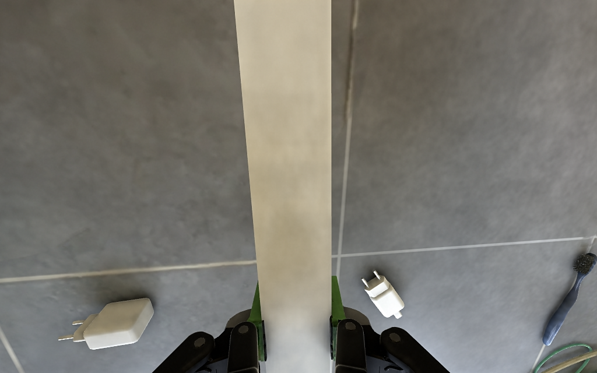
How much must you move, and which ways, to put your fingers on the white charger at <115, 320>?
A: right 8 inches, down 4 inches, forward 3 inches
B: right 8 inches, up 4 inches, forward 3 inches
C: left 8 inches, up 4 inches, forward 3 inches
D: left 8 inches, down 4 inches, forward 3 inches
D: left 8 inches, down 4 inches, forward 3 inches
